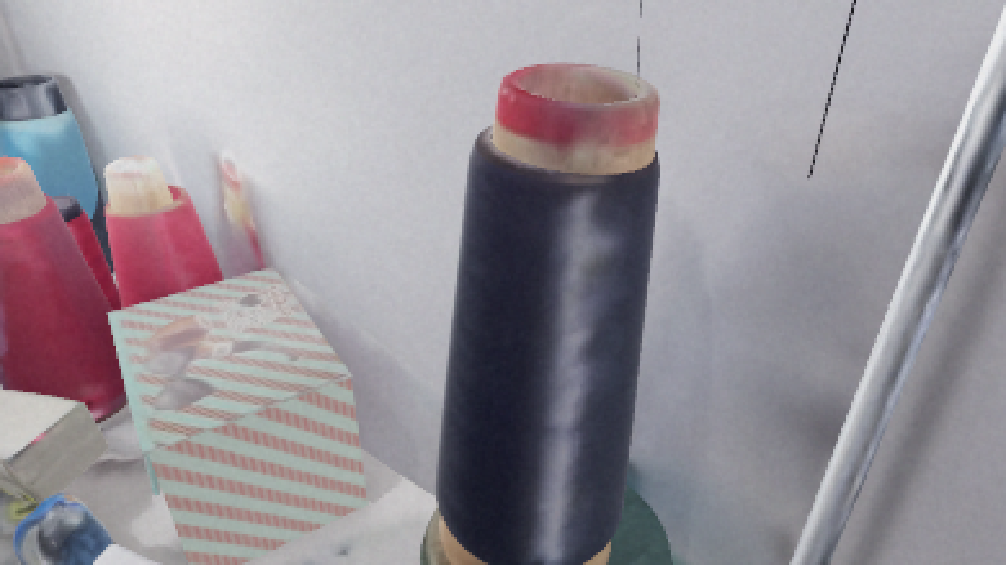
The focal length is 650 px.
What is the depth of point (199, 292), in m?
0.401
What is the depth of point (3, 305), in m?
0.386
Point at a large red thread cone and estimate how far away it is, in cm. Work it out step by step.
Location: (150, 254)
Edge pixels: (134, 155), (173, 293)
Size in the image = √((173 - 134)² + (293 - 155)²) = 143 px
Physical size ≈ 8.7 cm
Depth = focal length × physical size / size in the image = 650 × 8.7 / 143 = 39.5 cm
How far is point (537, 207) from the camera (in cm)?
15.4
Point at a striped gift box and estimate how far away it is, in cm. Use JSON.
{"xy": [266, 424], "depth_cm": 32.3}
